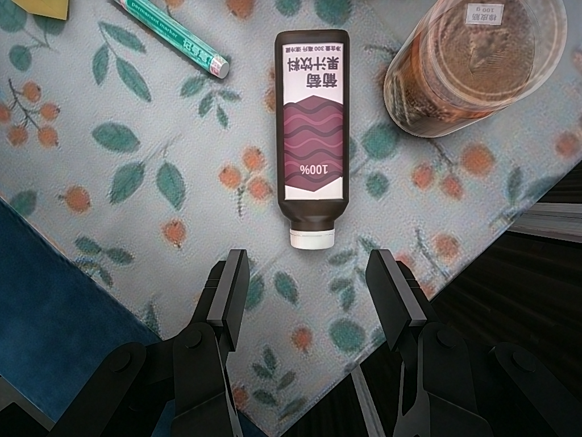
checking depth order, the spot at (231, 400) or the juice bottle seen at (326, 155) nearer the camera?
the spot at (231, 400)
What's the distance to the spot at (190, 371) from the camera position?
approx. 2.4in
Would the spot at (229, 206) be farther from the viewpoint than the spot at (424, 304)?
yes
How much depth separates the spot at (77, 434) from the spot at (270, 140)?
approx. 6.1in
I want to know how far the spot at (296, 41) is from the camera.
approx. 6.2in
